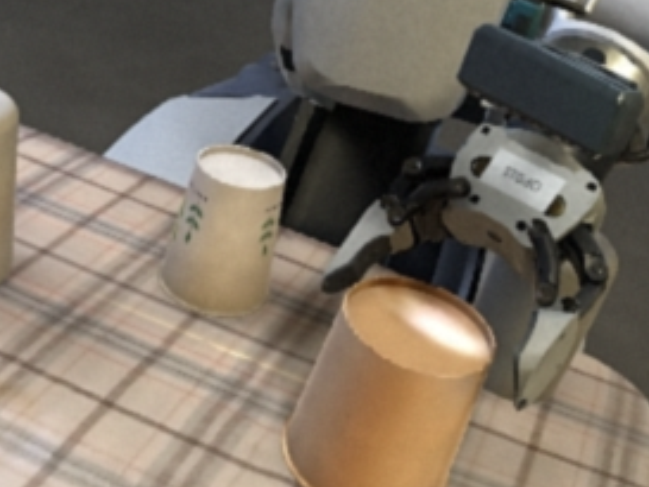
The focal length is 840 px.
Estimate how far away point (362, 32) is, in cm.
60.4
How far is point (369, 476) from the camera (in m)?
0.38
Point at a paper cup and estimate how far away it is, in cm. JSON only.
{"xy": [241, 217], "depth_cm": 46.5}
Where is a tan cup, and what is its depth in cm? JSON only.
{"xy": [410, 369], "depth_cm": 35.3}
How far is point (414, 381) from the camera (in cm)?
35.5
